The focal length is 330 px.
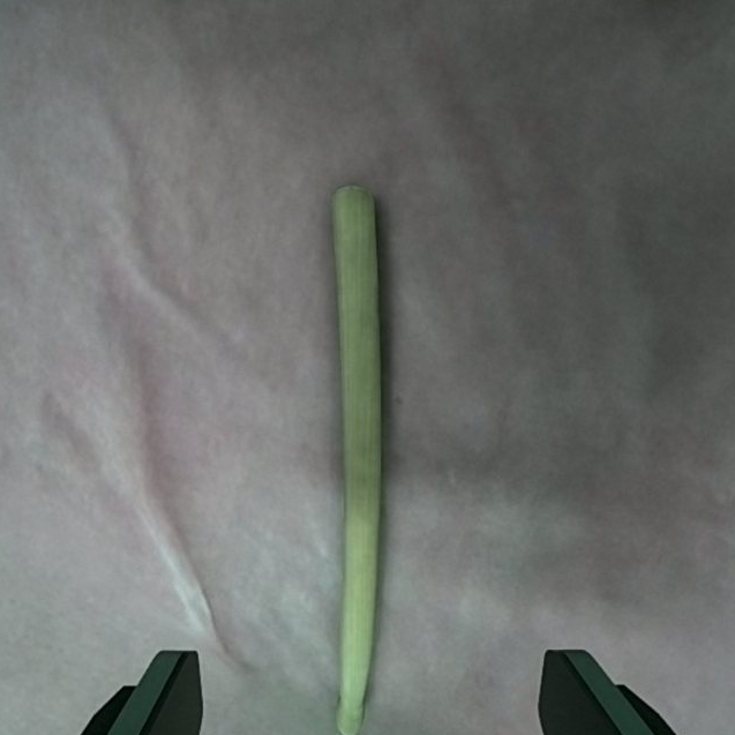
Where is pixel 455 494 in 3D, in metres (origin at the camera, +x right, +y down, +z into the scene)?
(0.039, 0.060, 0.148)

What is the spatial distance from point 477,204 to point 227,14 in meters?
0.111

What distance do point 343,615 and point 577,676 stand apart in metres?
0.107

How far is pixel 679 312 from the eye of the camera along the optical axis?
14.9cm

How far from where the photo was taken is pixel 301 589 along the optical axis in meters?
0.145

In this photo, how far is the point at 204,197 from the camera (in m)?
0.130

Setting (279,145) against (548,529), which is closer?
(279,145)

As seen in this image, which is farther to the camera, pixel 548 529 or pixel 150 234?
pixel 548 529

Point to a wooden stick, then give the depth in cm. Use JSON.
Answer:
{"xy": [360, 392], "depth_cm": 12.5}

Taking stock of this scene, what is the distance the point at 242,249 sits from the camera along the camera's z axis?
13.2cm

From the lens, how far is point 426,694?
0.155 metres

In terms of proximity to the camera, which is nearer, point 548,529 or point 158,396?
point 158,396

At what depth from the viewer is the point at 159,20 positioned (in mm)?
124

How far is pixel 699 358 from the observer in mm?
151

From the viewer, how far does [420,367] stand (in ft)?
0.465

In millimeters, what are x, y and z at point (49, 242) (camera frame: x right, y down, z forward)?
(-126, -48, 126)

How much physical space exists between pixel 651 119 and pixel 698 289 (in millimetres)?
68
